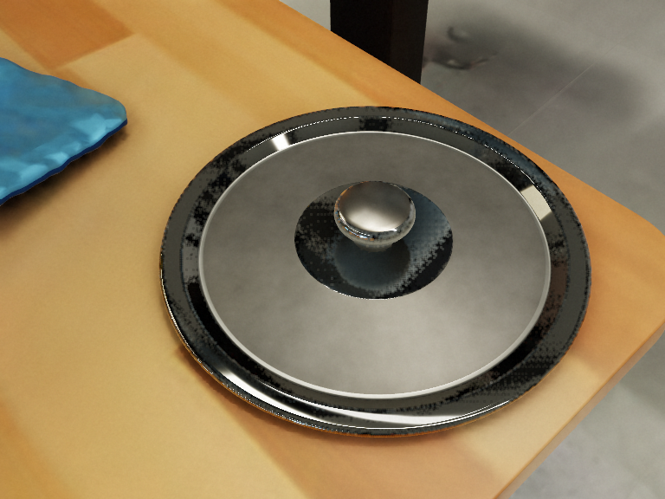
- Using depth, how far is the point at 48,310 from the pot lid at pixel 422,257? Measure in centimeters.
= 8.4
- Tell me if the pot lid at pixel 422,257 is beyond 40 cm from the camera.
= Nope
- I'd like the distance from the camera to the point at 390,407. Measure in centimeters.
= 14.0
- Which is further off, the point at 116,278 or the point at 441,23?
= point at 441,23
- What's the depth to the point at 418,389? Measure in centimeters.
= 14.5
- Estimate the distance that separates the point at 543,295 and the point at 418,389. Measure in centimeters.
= 3.7
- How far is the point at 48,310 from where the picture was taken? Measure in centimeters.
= 16.0
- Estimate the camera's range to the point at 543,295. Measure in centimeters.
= 16.0
